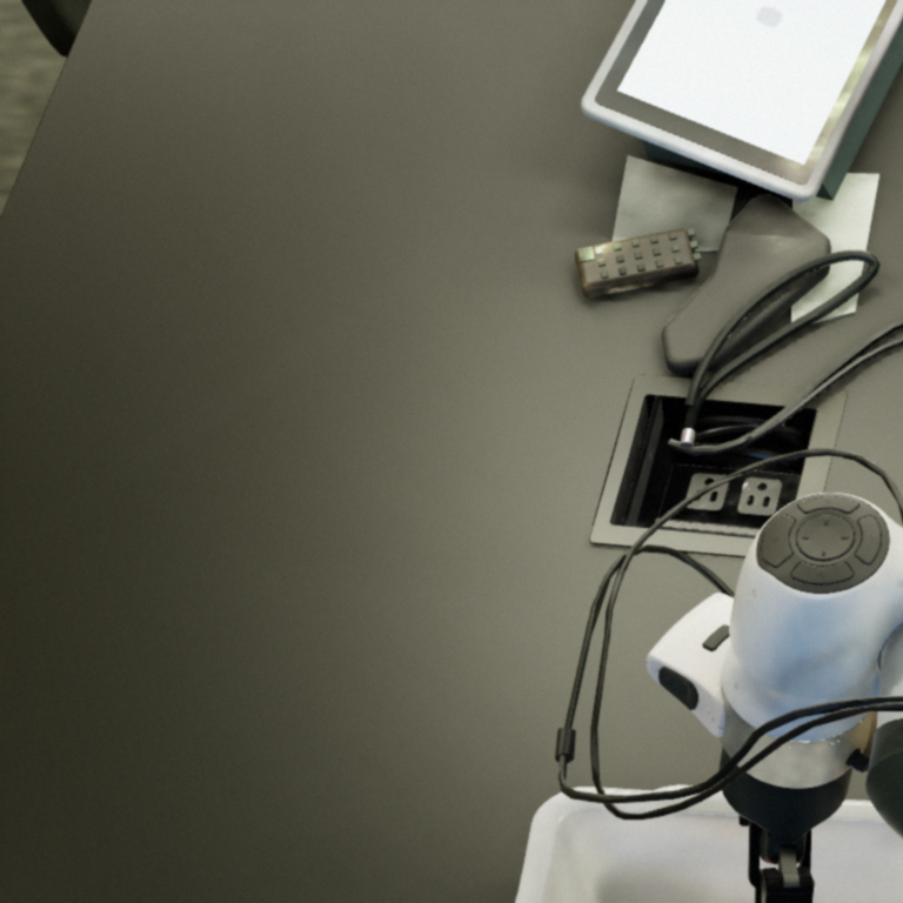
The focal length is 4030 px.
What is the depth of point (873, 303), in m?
2.954
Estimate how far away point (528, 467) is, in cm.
289.8
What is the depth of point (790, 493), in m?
2.859
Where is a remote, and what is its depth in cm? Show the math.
Pixel: (634, 268)
Endpoints: (578, 274), (694, 251)
Apparent size = sqrt((694 - 578)**2 + (274 - 251)**2) = 118 px
Physical size ~ 8.8 cm
Depth = focal length * physical size / apparent size = 4030 * 8.8 / 118 = 300.5 cm
